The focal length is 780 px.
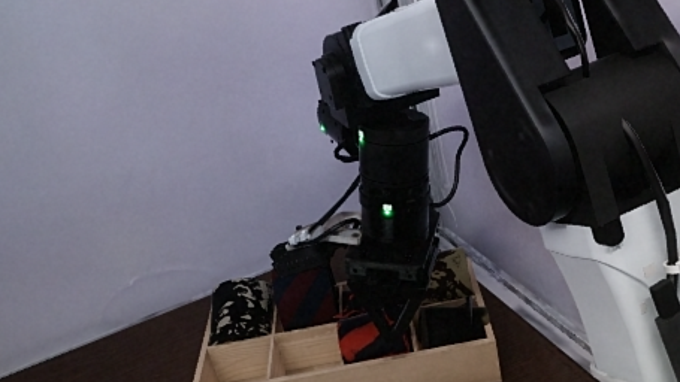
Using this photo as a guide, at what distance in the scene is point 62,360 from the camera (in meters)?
0.99

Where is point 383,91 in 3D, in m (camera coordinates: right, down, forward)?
(0.030, -0.068, 0.530)

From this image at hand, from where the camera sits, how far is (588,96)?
33.7 centimetres

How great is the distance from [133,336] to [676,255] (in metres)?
0.79

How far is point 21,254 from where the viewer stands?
3.229ft

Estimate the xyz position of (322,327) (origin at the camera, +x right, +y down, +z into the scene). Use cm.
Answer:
(-1.9, 14.7, 83.9)

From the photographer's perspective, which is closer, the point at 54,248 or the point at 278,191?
the point at 54,248

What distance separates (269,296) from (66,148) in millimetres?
312

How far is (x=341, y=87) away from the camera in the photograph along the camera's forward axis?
56.7cm

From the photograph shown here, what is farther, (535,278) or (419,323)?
(535,278)

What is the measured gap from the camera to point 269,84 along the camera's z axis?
103.0cm

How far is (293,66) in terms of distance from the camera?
103.4cm

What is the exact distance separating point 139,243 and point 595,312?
0.77 meters

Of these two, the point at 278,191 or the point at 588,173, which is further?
the point at 278,191

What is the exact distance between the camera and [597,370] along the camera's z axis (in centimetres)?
39.3

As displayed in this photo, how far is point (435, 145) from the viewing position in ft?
3.65

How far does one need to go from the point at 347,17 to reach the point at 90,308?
513 millimetres

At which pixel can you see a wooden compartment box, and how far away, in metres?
[223,372], 0.864 metres
